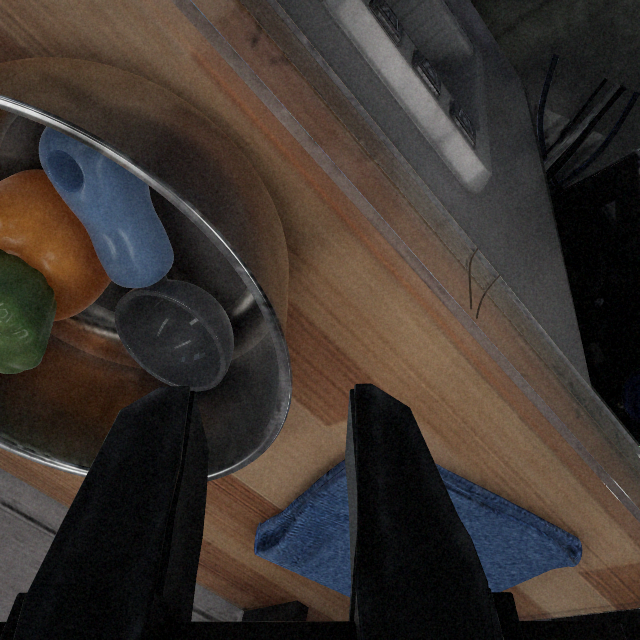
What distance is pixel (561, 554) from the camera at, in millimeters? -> 226 mm
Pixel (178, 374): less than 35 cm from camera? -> yes
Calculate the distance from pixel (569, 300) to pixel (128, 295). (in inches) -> 10.4 in
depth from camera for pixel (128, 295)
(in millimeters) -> 158 mm
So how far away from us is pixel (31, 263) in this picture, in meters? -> 0.139 m
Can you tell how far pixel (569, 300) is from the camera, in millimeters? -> 333 mm
